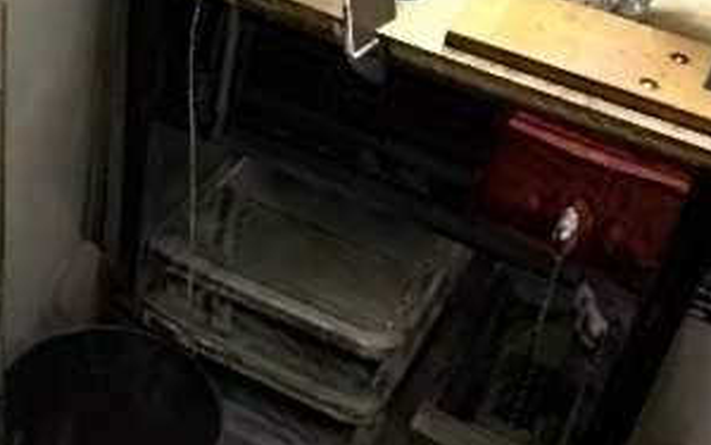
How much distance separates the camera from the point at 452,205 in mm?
1239

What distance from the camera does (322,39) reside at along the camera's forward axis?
47.11 inches

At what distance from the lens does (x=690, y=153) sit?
1084 millimetres

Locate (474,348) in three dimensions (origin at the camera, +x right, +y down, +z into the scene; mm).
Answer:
(155, 166, 1632)

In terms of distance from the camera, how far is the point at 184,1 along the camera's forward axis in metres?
1.238

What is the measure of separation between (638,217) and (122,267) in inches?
25.21

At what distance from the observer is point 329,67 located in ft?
3.975

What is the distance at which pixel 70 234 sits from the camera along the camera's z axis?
1.361 metres

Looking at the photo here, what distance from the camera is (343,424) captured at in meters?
1.468

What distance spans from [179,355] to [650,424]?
1035 millimetres

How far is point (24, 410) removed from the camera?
138.6 centimetres

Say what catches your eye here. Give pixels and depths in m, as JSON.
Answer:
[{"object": "wooden board", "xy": [681, 74], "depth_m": 1.134}]

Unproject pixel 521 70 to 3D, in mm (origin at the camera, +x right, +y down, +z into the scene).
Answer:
(153, -141, 1122)
